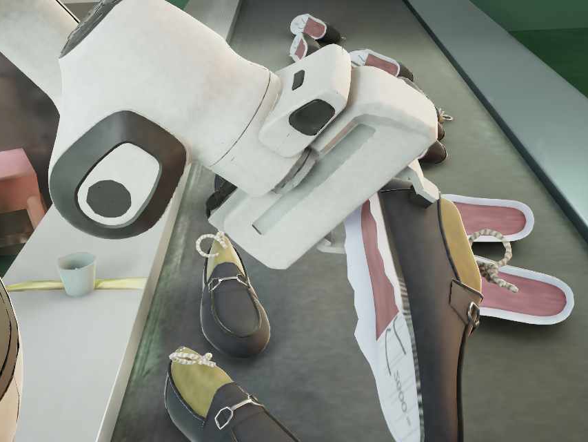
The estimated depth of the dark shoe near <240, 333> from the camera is 1027 millimetres.
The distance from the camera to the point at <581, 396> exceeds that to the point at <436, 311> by 349 millimetres.
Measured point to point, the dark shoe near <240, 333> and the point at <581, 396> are 405 millimetres apart.
